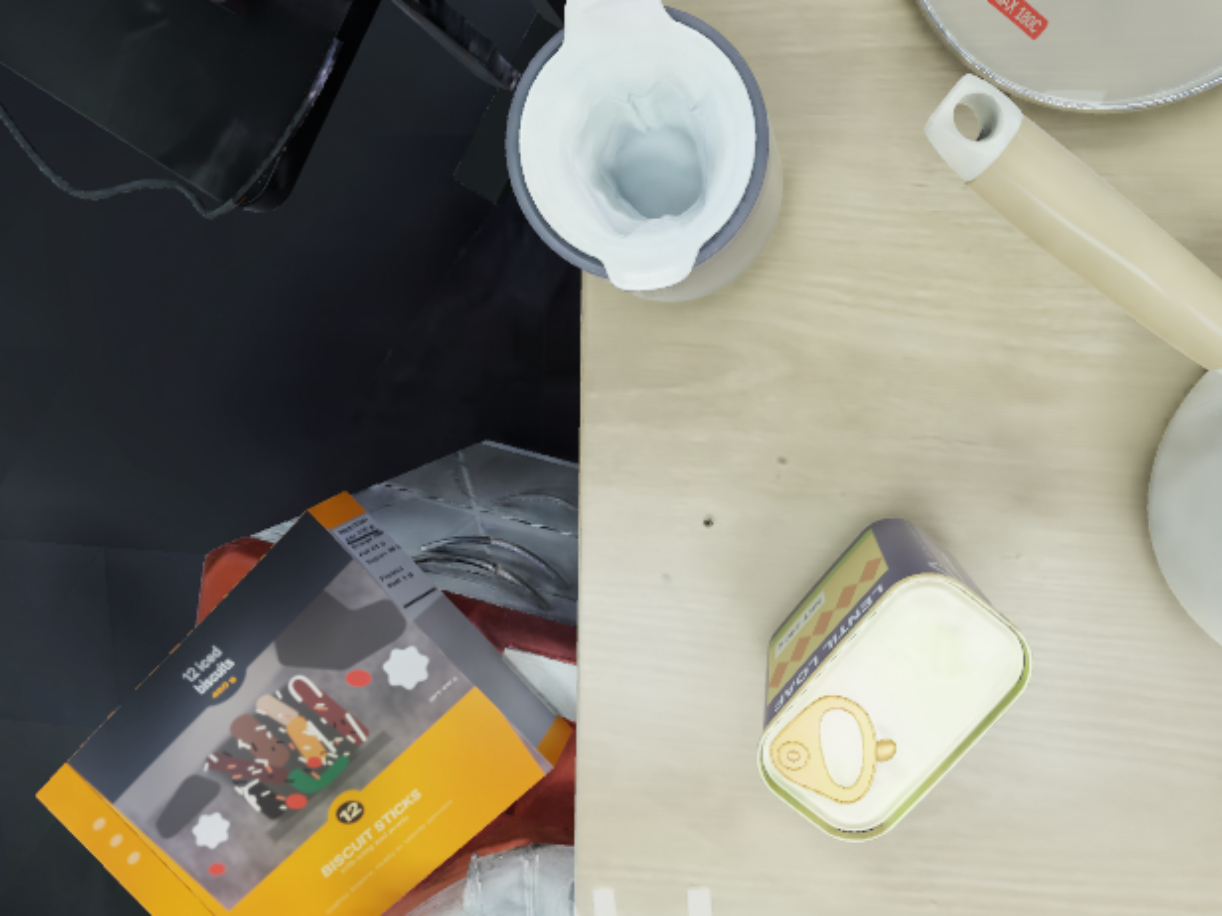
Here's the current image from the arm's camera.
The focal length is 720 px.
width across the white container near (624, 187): 77 millimetres
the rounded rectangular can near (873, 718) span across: 104 millimetres
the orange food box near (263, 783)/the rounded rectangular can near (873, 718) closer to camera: The rounded rectangular can
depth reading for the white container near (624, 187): 284 millimetres
